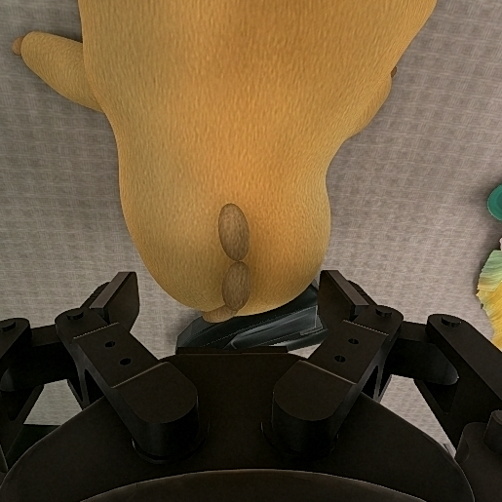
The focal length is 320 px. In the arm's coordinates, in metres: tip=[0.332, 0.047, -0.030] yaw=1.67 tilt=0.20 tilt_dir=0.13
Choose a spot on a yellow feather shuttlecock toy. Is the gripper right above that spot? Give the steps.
Yellow feather shuttlecock toy: at (501, 307)
Going straight down, the gripper lands at: (227, 237)
Offset right in the picture ≈ 0.209 m
Offset up in the picture ≈ -0.064 m
Picture right, in the arm's axes = (cos(yaw), sin(yaw)) = (cos(1.67), sin(1.67)) = (-0.099, 0.995)
Picture up, in the arm's axes = (-sin(yaw), cos(yaw)) = (-0.995, -0.099)
Move = offset right * picture right + offset up * picture up = 0.209 * (-0.099, 0.995) + (-0.064) * (-0.995, -0.099) = (0.043, 0.214) m
Target = tip + move = (0.332, 0.047) + (0.043, 0.214) = (0.375, 0.261) m
Distance to move = sqrt(0.043^2 + 0.214^2) = 0.218 m
Lined up (within 0.02 m)? 0.218 >= 0.02, so no
